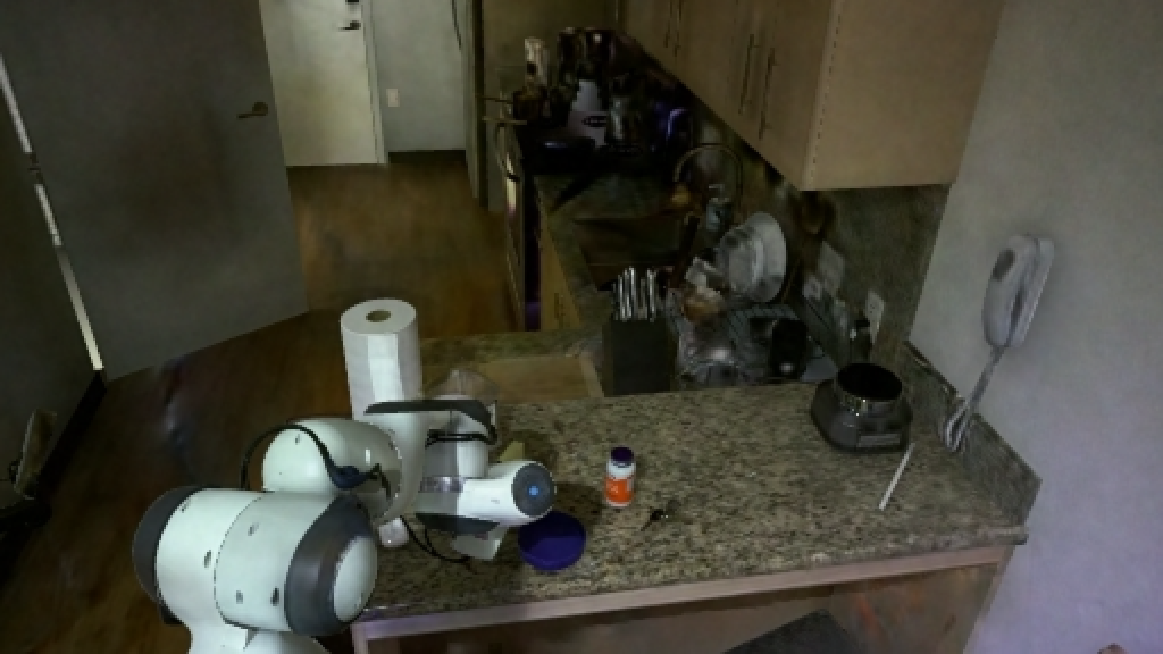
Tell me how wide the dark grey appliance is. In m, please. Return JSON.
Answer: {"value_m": 0.20}
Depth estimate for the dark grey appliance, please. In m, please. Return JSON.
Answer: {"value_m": 1.63}
